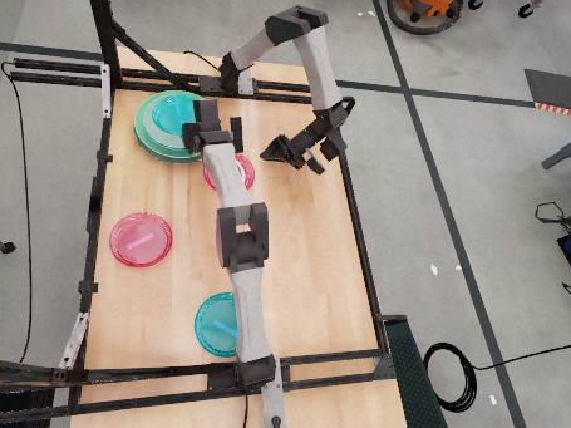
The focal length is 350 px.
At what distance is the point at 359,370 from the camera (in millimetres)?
889

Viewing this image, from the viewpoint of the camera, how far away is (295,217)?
1.05 metres

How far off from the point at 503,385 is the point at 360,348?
1450 mm

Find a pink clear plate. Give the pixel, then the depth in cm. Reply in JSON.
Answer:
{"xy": [132, 244], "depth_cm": 88.1}

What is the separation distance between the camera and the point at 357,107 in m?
2.57

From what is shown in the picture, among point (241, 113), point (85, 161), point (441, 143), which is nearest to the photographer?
point (241, 113)

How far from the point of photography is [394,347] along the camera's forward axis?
122.3 centimetres

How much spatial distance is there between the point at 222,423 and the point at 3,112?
2.08 meters

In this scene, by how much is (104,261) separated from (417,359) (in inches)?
41.76

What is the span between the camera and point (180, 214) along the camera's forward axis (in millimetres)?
956

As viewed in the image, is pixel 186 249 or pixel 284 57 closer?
pixel 186 249

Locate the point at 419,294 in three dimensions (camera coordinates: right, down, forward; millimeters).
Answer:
(749, 455, 1996)

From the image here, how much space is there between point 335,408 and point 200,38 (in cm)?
251.0

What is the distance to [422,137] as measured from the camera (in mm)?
2593

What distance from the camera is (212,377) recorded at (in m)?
0.79

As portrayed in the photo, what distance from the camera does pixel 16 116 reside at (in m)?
1.86

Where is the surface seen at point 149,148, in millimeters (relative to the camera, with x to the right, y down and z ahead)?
(-406, -194, 1018)

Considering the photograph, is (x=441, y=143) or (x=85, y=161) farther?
(x=441, y=143)
